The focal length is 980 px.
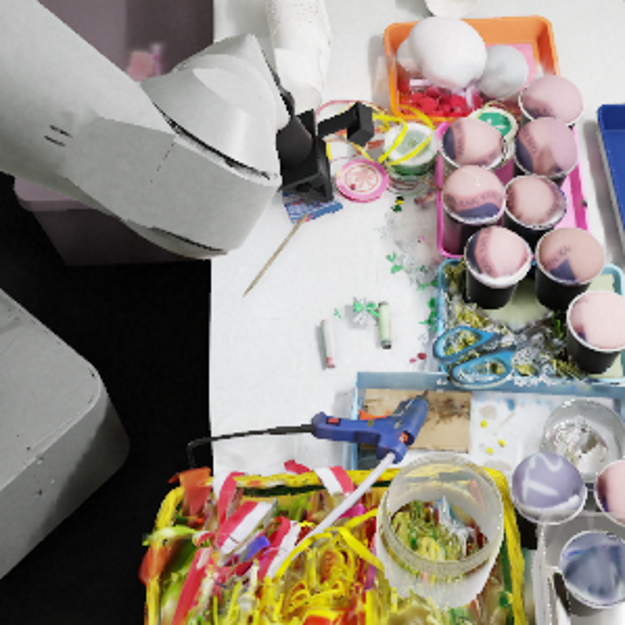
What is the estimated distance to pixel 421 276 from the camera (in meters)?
1.199

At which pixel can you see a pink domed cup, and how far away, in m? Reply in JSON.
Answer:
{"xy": [456, 195], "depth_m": 1.129}

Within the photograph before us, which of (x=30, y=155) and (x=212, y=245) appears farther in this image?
(x=212, y=245)

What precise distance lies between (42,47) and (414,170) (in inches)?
29.66

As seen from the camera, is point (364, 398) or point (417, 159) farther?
point (417, 159)

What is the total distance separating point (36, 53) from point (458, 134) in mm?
697

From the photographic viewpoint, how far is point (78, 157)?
59.1 cm

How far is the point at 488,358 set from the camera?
109.9cm

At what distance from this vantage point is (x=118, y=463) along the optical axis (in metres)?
1.420

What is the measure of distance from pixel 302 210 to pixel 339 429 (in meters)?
0.347

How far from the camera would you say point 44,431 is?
1.260 meters

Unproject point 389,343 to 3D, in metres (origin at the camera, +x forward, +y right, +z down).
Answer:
(1.145, 0.092, 0.037)

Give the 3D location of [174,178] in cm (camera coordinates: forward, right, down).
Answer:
(61.9, -8.5, -8.2)

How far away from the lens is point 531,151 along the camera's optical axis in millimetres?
1164

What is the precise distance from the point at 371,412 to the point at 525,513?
0.228 meters

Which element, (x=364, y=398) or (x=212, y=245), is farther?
(x=364, y=398)

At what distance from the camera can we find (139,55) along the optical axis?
168.6 centimetres

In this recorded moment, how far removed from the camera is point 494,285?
1.098 m
